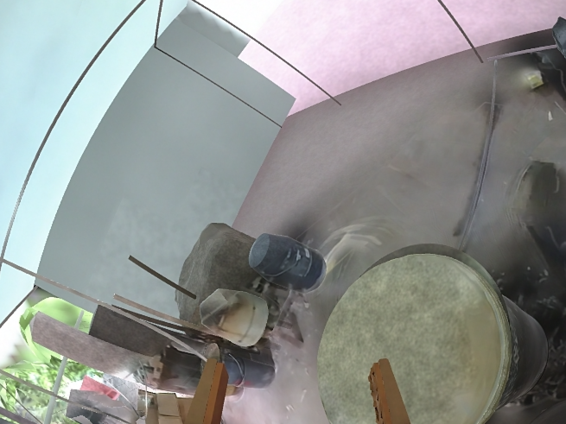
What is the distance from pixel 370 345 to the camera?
0.500 metres

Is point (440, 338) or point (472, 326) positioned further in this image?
point (440, 338)

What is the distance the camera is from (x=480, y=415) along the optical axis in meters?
0.266

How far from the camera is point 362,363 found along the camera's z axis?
49.4 centimetres

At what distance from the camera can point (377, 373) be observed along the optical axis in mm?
99

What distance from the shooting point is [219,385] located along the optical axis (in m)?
0.097

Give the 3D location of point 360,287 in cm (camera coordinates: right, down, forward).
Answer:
(16.5, 16.4, 58.5)

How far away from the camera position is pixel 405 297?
0.486 metres

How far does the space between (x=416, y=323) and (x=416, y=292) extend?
59 mm

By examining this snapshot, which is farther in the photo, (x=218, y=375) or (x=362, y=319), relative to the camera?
(x=362, y=319)

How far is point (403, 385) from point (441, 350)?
9.3 cm

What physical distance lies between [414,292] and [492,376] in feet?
0.721

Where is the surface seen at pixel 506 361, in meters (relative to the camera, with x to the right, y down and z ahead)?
(0.317, 0.222, 0.284)

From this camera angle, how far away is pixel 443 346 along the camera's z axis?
0.377 metres

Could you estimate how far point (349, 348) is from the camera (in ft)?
1.755

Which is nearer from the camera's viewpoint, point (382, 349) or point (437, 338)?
point (437, 338)

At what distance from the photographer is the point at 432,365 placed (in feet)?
1.237

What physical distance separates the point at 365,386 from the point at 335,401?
0.262ft

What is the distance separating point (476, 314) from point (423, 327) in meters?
0.100

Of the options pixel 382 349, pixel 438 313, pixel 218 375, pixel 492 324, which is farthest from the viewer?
pixel 382 349

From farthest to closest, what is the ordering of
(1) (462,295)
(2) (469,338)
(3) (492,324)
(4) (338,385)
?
1. (4) (338,385)
2. (1) (462,295)
3. (2) (469,338)
4. (3) (492,324)

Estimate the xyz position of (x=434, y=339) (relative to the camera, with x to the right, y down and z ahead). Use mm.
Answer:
(248, 216, 398)

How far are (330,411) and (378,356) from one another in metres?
0.160
